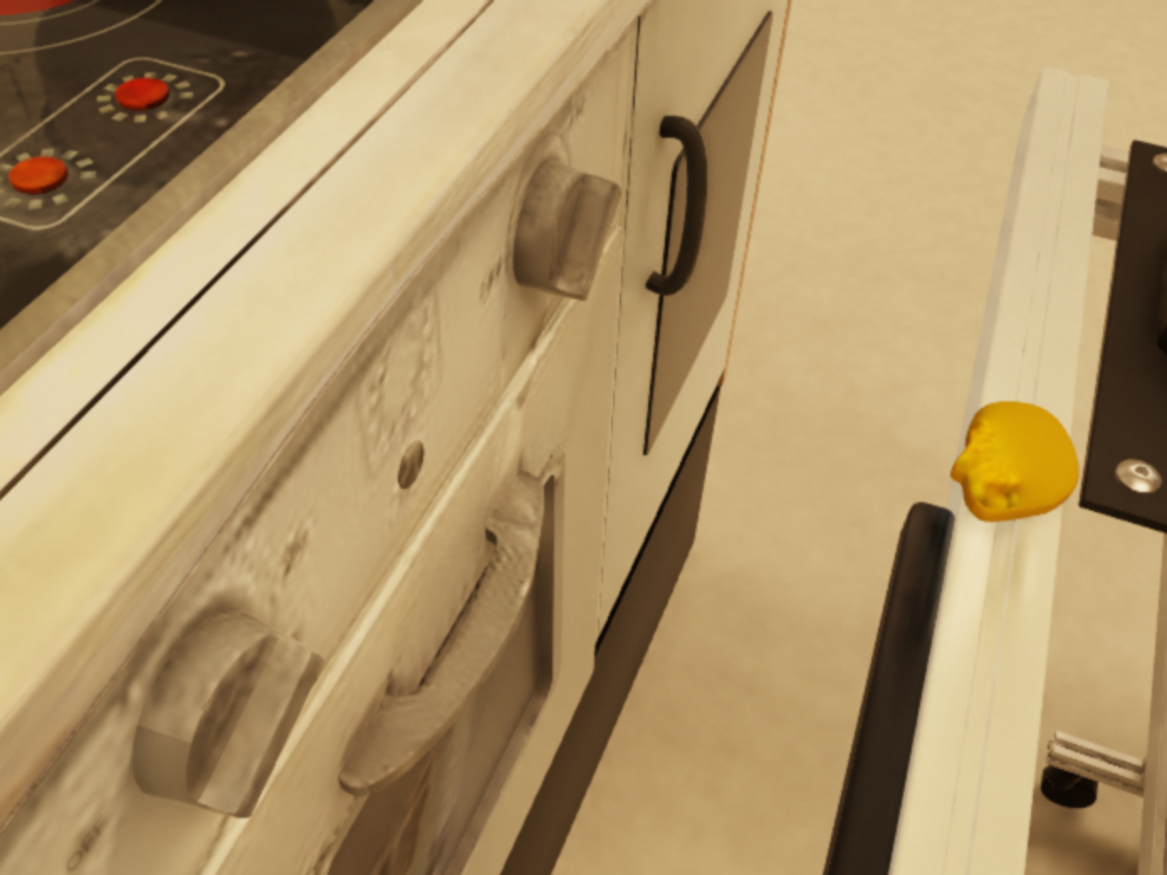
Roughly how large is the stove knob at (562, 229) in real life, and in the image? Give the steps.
Physical span ~ 3.8 cm
Endpoints: (542, 292), (581, 171)
Span in pixels = sqrt((581 - 542)**2 + (292 - 171)**2) = 127 px
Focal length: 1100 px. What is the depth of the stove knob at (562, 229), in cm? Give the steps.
Depth = focal length * physical span / span in pixels = 1100 * 3.8 / 127 = 32.9 cm
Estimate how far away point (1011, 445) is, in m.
0.23
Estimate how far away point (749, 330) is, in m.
1.24
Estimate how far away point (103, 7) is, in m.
0.29
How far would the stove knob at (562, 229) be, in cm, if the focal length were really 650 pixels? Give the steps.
Depth = focal length * physical span / span in pixels = 650 * 3.8 / 127 = 19.4 cm
